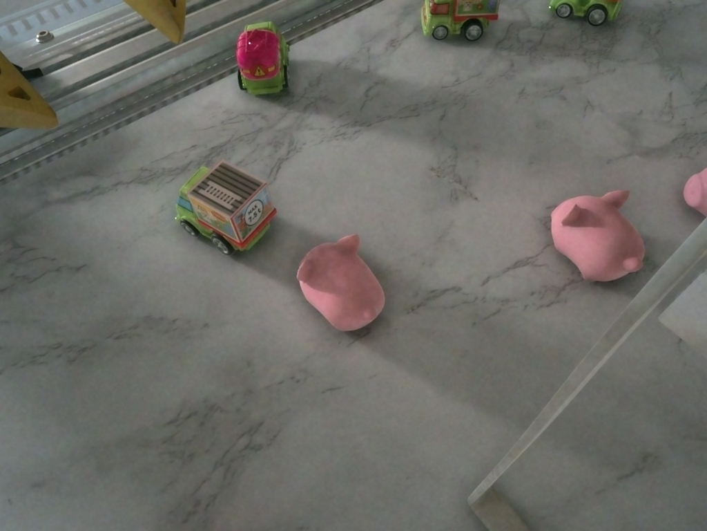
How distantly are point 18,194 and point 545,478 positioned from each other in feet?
0.999

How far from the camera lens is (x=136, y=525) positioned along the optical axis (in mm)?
196

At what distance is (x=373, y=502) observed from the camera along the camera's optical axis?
0.198 metres

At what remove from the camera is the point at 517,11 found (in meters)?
0.374

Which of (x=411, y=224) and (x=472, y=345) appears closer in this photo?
(x=472, y=345)

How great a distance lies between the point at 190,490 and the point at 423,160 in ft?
0.670

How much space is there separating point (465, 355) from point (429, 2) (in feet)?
0.817

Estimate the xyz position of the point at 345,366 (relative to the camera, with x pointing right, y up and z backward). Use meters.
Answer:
(-0.004, -0.045, -0.228)

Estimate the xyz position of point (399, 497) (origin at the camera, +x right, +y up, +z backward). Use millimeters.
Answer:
(18, -89, -199)

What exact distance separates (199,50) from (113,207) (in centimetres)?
14.6

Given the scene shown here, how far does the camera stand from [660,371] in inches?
8.77

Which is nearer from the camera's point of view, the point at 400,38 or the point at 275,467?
the point at 275,467

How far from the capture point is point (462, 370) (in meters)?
0.226

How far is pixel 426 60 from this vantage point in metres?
0.346

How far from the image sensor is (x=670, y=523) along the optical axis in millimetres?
191

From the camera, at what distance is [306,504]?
0.198 metres

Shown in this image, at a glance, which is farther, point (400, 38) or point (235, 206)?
point (400, 38)
